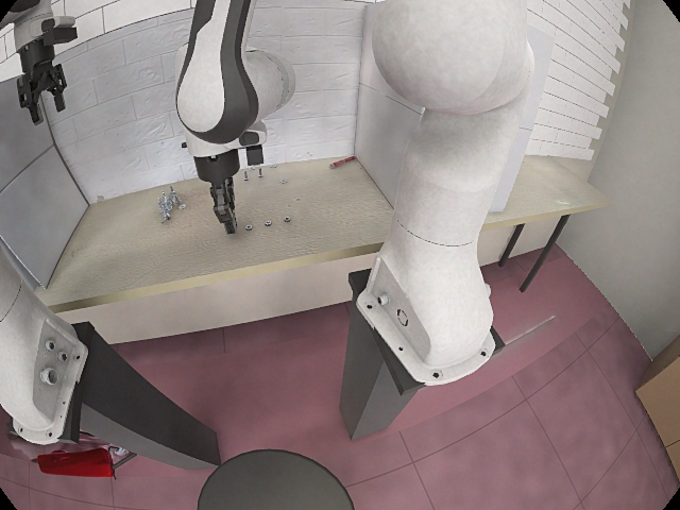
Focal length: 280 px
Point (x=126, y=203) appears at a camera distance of 61.8cm.
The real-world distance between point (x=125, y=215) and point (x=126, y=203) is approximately 6.8cm.
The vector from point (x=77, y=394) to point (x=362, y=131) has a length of 83.8cm.
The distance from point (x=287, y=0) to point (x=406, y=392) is 81.5cm.
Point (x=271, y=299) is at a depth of 117.5cm.
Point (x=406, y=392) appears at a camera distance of 31.1cm.
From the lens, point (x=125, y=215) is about 57.7cm away.
